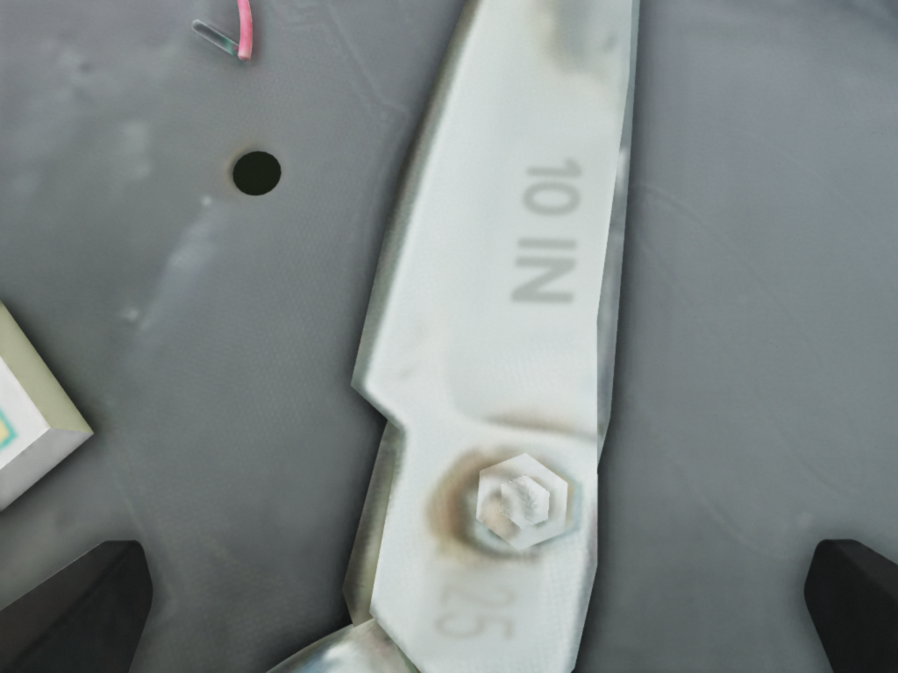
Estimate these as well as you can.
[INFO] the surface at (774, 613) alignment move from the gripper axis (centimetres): 4.7 right and 1.8 down
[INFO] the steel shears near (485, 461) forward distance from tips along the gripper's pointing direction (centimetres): 1.1
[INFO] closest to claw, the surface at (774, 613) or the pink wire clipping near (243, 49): surface at (774, 613)
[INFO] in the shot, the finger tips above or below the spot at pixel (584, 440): below
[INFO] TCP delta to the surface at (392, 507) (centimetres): 1.2 left, 0.4 up and 0.7 forward
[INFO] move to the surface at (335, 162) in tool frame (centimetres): 2.5 left, 4.4 up and 5.4 forward
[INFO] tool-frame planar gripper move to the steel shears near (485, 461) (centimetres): 0.1 right and 0.9 up
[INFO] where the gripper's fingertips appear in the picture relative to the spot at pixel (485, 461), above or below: below
